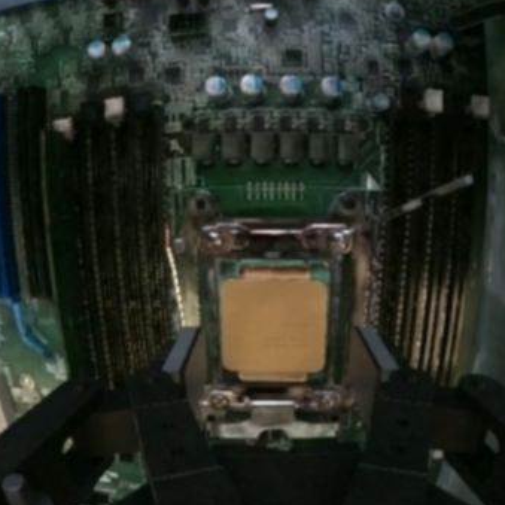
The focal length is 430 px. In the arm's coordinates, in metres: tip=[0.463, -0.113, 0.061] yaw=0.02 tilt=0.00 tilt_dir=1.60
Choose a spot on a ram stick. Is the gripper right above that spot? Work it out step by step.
Ram stick: pixel (58, 173)
Spot straight below the gripper: (276, 330)
Error right in the picture ≈ -0.080 m
Error up in the picture ≈ 0.066 m
Picture right, in the arm's axes = (cos(yaw), sin(yaw)) = (cos(0.02), sin(0.02)) = (1.000, 0.020)
Picture up, in the arm's axes = (-sin(yaw), cos(yaw)) = (-0.020, 1.000)
Move = error right × picture right + error up × picture up = -0.080 × (1.000, 0.020) + 0.066 × (-0.020, 1.000) = (-0.081, 0.064) m
New position = tip + move = (0.463, -0.113) + (-0.081, 0.064) = (0.382, -0.049) m
Distance to move = √((-0.081)² + 0.064²) = 0.103 m
Lined up (within 0.02 m)? 0.103 ≥ 0.02, so no
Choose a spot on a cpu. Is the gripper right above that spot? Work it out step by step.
Cpu: pixel (286, 298)
Spot straight below the gripper: (276, 330)
Error right in the picture ≈ 0.004 m
Error up in the picture ≈ 0.014 m
Picture right, in the arm's axes = (cos(yaw), sin(yaw)) = (cos(0.02), sin(0.02)) = (1.000, 0.020)
Picture up, in the arm's axes = (-sin(yaw), cos(yaw)) = (-0.020, 1.000)
Move = error right × picture right + error up × picture up = 0.004 × (1.000, 0.020) + 0.014 × (-0.020, 1.000) = (0.004, 0.014) m
New position = tip + move = (0.463, -0.113) + (0.004, 0.014) = (0.467, -0.099) m
Distance to move = √(0.004² + 0.014²) = 0.015 m
Lined up (within 0.02 m)? 0.015 < 0.02, so yes
